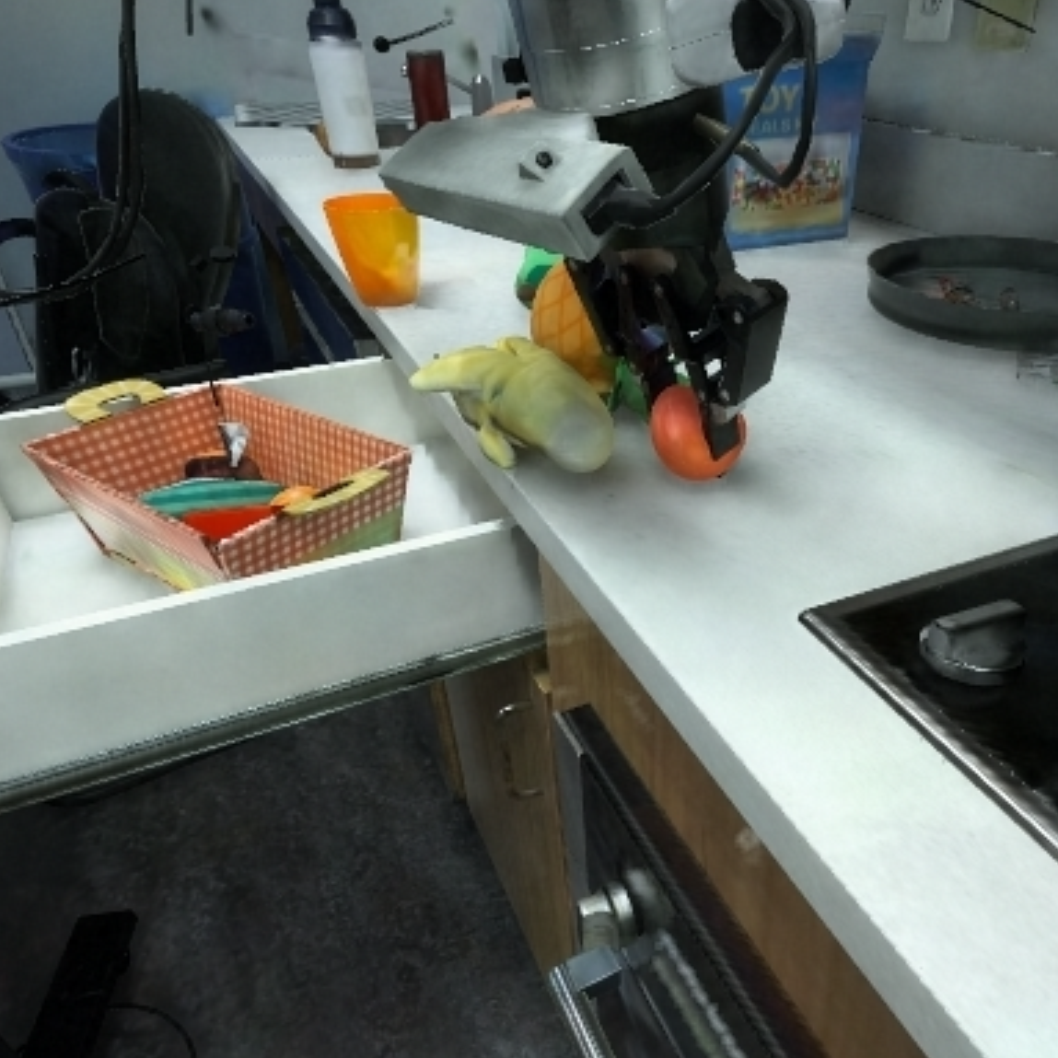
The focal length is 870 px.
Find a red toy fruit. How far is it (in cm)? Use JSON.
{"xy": [675, 421], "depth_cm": 47.5}
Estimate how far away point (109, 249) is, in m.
0.450
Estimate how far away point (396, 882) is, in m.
1.354
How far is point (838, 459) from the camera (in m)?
0.532
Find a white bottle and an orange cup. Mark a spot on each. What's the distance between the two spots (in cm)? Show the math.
White bottle: at (332, 84), depth ≈ 129.2 cm
Orange cup: at (368, 238), depth ≈ 73.2 cm
Gap in the image plane ≈ 55.3 cm
Depth gap = 129.2 − 73.2 = 56.0 cm
Straight-line distance = √(gap in the image plane² + depth gap²) = √(55.3² + 56.0²) = 78.7 cm
